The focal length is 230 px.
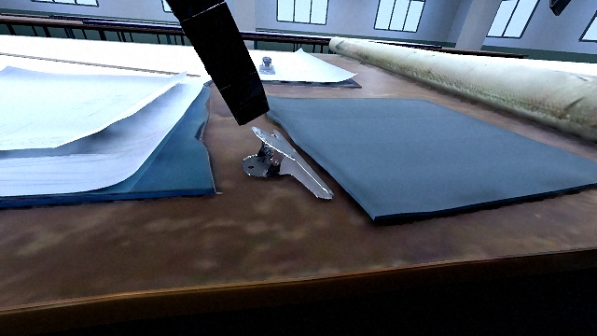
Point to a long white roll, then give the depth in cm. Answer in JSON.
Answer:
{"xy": [515, 96], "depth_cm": 44.1}

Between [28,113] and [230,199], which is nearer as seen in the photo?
[230,199]

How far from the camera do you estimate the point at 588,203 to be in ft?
0.72

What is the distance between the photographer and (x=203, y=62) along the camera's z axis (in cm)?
12.1

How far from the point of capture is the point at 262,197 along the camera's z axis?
19.5 cm

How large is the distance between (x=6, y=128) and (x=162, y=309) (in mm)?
315

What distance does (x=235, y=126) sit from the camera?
1.075ft

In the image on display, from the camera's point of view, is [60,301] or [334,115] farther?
[334,115]

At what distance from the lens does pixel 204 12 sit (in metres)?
0.11

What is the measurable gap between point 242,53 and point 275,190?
0.12 metres

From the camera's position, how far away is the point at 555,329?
0.76 meters

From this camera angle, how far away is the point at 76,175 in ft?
0.64

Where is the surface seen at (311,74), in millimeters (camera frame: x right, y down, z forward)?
(40, -300, 723)

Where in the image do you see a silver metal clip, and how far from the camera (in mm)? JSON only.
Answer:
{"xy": [267, 162], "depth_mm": 242}

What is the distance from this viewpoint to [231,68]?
0.13 meters

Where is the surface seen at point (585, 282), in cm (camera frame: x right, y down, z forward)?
(116.8, 46.5, 92.0)

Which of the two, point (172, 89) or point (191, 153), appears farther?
point (172, 89)

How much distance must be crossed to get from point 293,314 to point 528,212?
2.413ft

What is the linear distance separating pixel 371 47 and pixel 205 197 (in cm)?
110.6
